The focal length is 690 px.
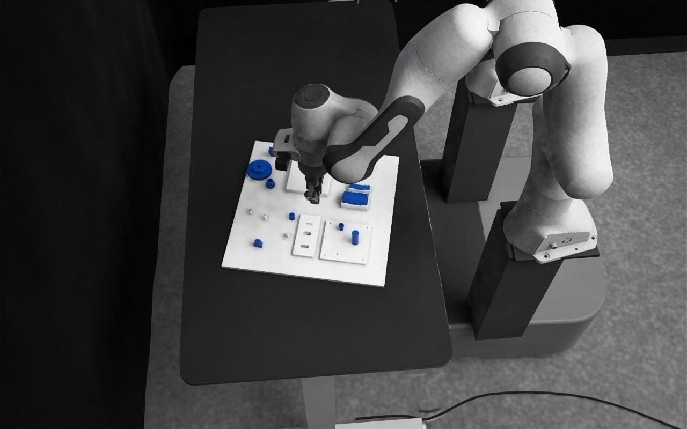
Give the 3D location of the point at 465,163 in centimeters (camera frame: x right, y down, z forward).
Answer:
(38.0, -16.0, 214.3)

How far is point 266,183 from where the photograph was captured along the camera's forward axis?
5.669 feet

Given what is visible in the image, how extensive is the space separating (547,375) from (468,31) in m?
1.535

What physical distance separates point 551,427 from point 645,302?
1.999 ft

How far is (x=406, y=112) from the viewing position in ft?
3.975

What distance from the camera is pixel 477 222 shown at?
228.4 cm

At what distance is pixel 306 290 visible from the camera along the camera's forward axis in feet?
5.184

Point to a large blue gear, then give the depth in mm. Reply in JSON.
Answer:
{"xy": [254, 169], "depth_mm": 1738}

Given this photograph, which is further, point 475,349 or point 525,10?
point 475,349

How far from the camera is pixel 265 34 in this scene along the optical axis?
2.054 metres

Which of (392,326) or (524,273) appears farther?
(524,273)

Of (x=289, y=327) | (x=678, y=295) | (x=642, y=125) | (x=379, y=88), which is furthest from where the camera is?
(x=642, y=125)

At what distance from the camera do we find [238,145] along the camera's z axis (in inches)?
71.52

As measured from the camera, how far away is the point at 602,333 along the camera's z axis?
2.391 metres

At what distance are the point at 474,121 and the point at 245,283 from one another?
839 millimetres

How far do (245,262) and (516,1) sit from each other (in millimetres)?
845

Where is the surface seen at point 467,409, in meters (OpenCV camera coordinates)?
(0.404, 0.637, 2.239)

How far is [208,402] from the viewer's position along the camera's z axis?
2.247 meters
